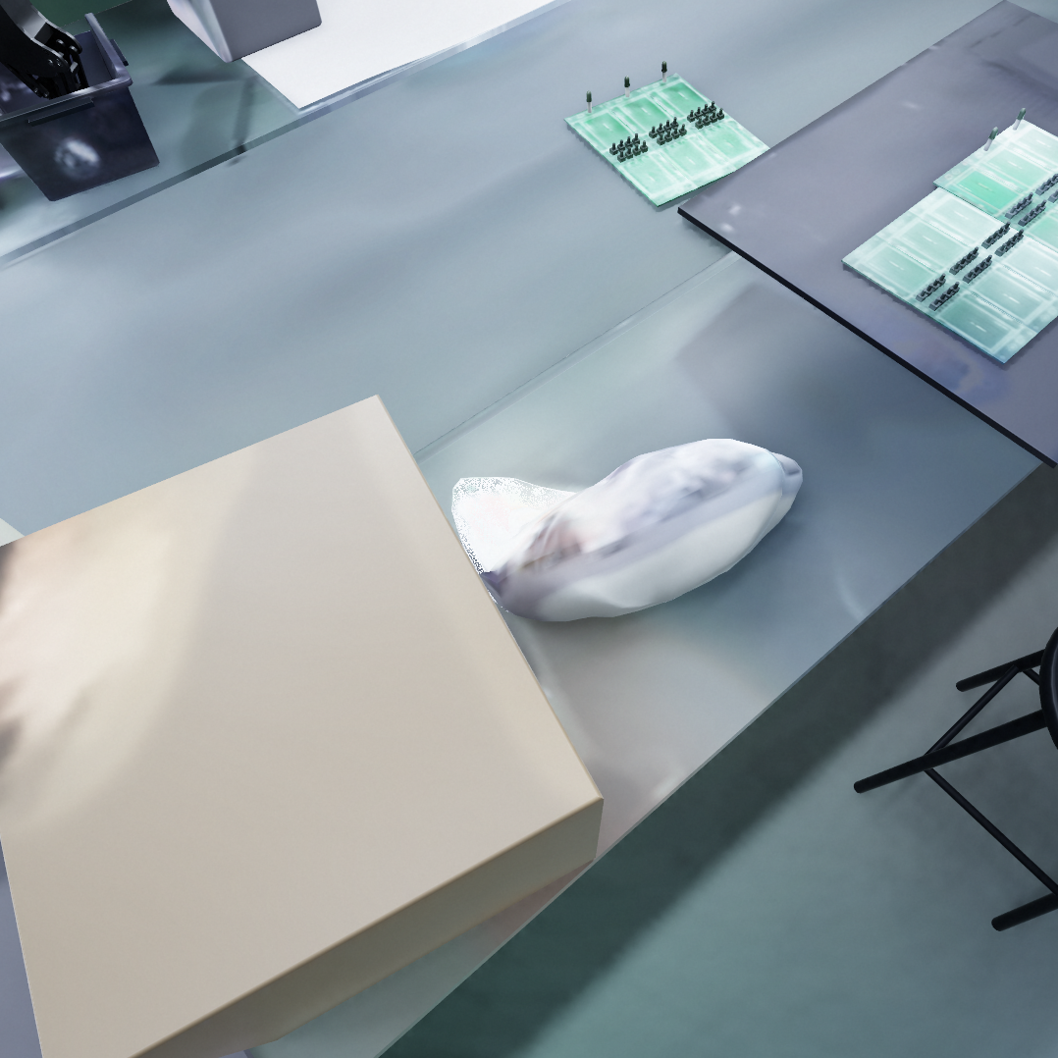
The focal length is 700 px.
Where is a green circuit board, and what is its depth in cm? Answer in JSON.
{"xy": [974, 266], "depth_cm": 58.0}
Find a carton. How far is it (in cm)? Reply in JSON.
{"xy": [246, 723], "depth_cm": 25.6}
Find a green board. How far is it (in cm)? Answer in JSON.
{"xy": [700, 145], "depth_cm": 66.9}
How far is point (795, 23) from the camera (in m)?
0.766
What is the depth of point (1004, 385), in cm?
53.3
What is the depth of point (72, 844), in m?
0.239
